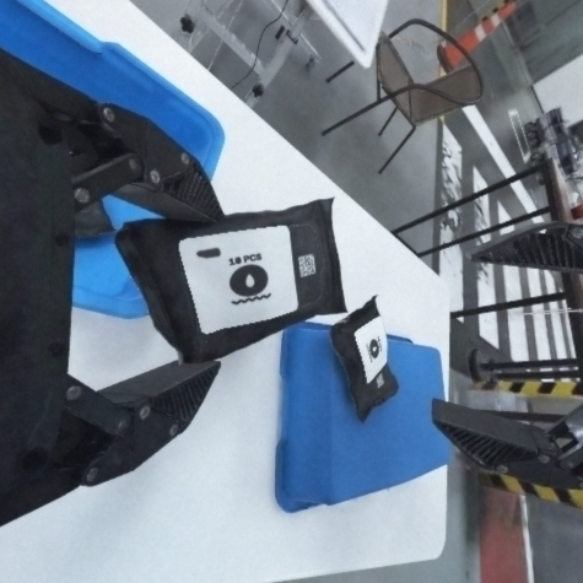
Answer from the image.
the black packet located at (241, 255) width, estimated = 8.1 centimetres
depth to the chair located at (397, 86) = 167.7 centimetres
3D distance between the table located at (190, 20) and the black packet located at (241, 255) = 120.2 centimetres
